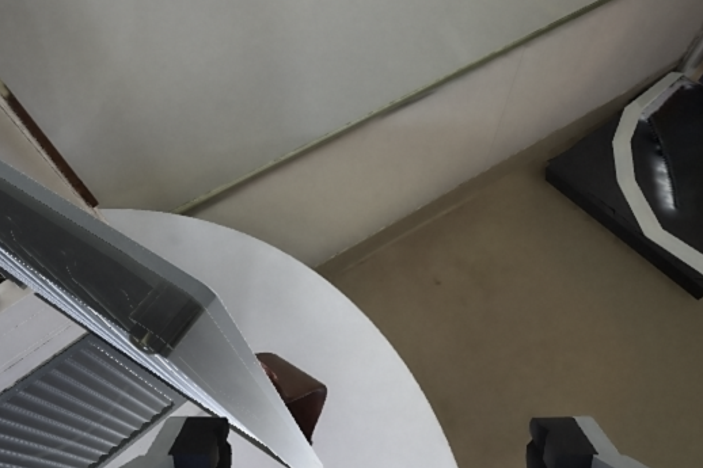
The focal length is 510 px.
> fingertips to the spot at (x=361, y=430), forward component along the approach axis only? Tell me briefly.
13.8 inches from the fingertips.
